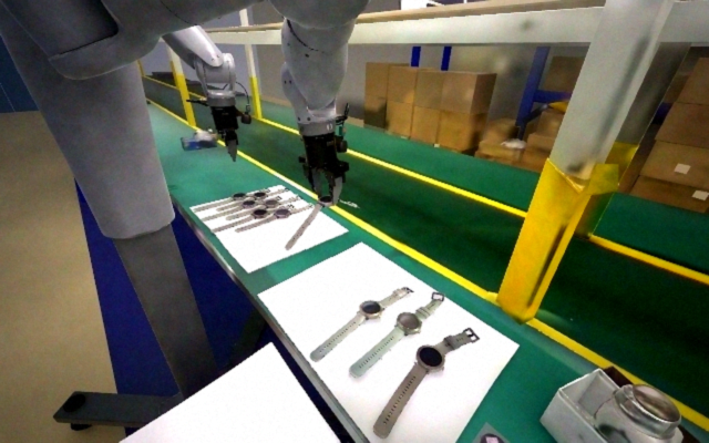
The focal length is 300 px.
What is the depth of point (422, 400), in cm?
44.4
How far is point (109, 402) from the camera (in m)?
1.022
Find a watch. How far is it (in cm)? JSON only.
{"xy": [322, 201], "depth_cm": 68.1}
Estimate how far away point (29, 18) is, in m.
0.294
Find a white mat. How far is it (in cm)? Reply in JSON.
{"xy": [369, 275], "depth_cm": 68.9}
